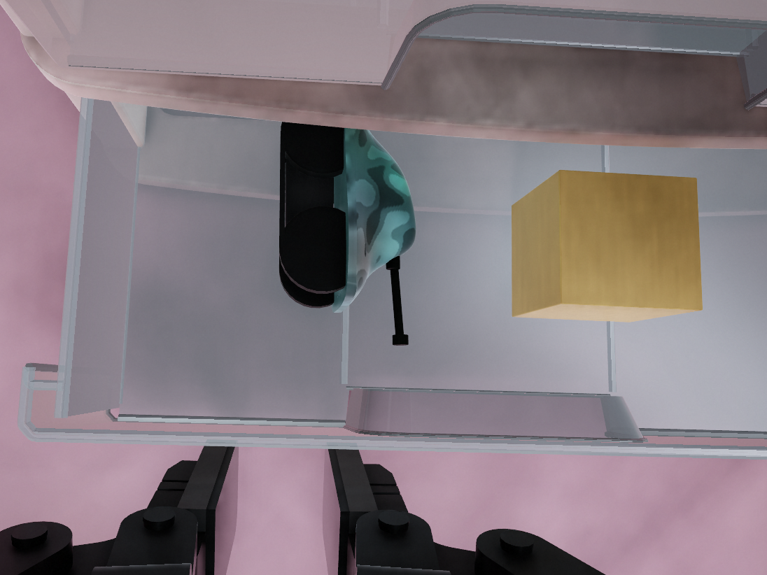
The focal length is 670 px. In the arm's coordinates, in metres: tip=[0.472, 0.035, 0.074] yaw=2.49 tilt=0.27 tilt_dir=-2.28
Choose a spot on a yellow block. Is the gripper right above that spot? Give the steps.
Yellow block: at (573, 249)
Going straight down, the gripper lands at: (279, 470)
Gap right in the image ≈ 0.066 m
Gap up in the image ≈ 0.057 m
Image right, in the arm's axes = (cos(yaw), sin(yaw)) = (cos(2.49), sin(2.49)) = (-0.795, 0.606)
Image up, in the arm's axes = (-sin(yaw), cos(yaw)) = (-0.606, -0.795)
Move = gap right × image right + gap up × image up = 0.066 × (-0.795, 0.606) + 0.057 × (-0.606, -0.795) = (-0.087, -0.005) m
New position = tip + move = (0.472, 0.035) + (-0.087, -0.005) = (0.385, 0.030) m
Distance to move = √((-0.087)² + (-0.005)²) = 0.087 m
Lined up (within 0.02 m)? 0.087 ≥ 0.02, so no
